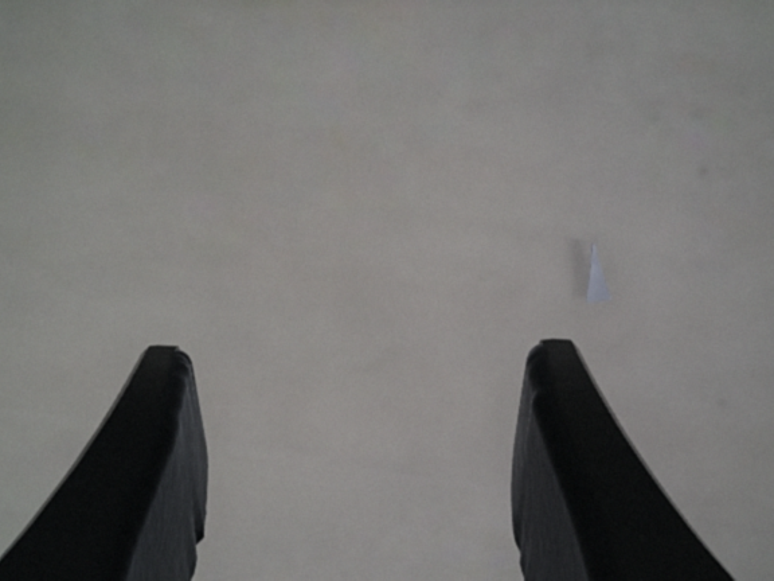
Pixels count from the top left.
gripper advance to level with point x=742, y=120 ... 9.8 centimeters
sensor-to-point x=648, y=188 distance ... 23.4 centimeters
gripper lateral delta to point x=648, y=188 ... right 5.9 centimeters
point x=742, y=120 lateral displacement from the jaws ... right 7.8 centimeters
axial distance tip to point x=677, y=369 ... 7.8 centimeters
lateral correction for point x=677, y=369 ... right 6.9 centimeters
